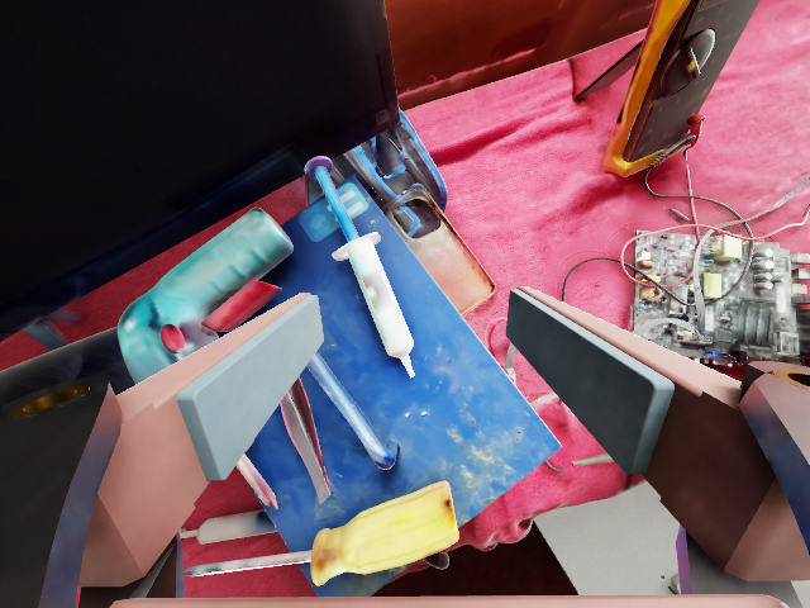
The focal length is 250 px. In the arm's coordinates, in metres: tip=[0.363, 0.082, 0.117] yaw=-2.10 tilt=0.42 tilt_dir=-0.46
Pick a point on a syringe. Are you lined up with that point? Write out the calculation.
Syringe: pixel (371, 289)
Where the gripper would land: (414, 316)
Error right in the picture ≈ -0.026 m
Error up in the picture ≈ 0.017 m
Picture right, in the arm's axes = (cos(yaw), sin(yaw)) = (cos(-2.10), sin(-2.10)) = (-0.505, -0.863)
Picture up, in the arm's axes = (-sin(yaw), cos(yaw)) = (0.863, -0.505)
Move = error right · picture right + error up · picture up = -0.026 · (-0.505, -0.863) + 0.017 · (0.863, -0.505) = (0.028, 0.014) m
New position = tip + move = (0.363, 0.082) + (0.028, 0.014) = (0.391, 0.096) m
Length of the move = √(0.028² + 0.014²) = 0.031 m
Lined up (within 0.02 m)? 0.031 ≥ 0.02, so no
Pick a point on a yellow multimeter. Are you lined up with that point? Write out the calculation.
Yellow multimeter: pixel (660, 82)
Where the gripper would land: (414, 316)
Error right in the picture ≈ 0.240 m
Error up in the picture ≈ 0.220 m
Picture right, in the arm's axes = (cos(yaw), sin(yaw)) = (cos(-2.10), sin(-2.10)) = (-0.505, -0.863)
Picture up, in the arm's axes = (-sin(yaw), cos(yaw)) = (0.863, -0.505)
Move = error right · picture right + error up · picture up = 0.240 · (-0.505, -0.863) + 0.220 · (0.863, -0.505) = (0.069, -0.318) m
New position = tip + move = (0.363, 0.082) + (0.069, -0.318) = (0.432, -0.236) m
Length of the move = √(0.069² + (-0.318)²) = 0.325 m
Lined up (within 0.02 m)? 0.325 ≥ 0.02, so no
